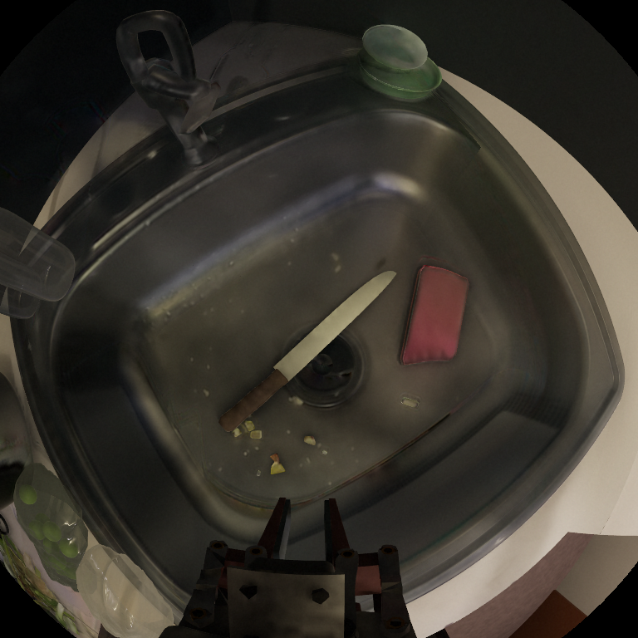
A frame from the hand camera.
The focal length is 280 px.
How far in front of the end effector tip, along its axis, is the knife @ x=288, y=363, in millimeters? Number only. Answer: 177
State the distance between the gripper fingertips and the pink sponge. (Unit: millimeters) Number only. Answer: 300
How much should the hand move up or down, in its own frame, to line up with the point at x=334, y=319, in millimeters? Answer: 157 up
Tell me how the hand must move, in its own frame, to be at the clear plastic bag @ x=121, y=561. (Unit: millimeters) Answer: 192 to the left, 115 down and 12 forward
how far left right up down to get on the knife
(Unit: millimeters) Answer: 30 to the left and 101 up
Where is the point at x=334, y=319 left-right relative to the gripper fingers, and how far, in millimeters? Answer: 27 to the right
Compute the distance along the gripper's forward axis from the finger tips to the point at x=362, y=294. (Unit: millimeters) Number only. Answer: 181
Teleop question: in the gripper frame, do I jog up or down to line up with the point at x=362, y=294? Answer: up
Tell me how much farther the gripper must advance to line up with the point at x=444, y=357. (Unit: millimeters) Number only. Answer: 175
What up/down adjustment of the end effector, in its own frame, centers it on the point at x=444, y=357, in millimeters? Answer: 105 up
